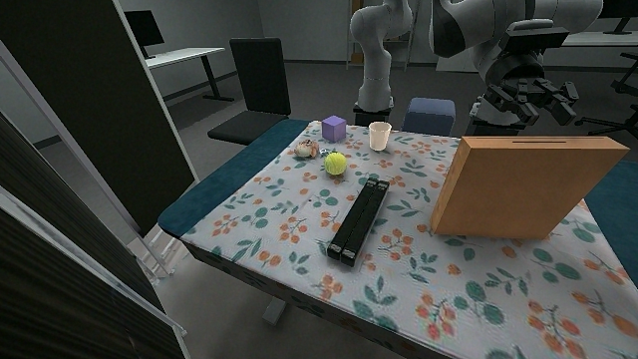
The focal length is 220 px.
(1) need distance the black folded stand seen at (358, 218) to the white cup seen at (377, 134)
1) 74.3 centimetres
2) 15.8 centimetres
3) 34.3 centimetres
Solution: 3
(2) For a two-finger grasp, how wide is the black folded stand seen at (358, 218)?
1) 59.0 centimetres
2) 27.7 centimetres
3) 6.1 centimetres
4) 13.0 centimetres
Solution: 3
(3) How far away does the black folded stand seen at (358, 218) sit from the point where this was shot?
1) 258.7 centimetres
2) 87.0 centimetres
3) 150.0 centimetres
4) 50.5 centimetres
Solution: 4
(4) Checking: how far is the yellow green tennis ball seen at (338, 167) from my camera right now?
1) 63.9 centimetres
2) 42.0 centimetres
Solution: 1
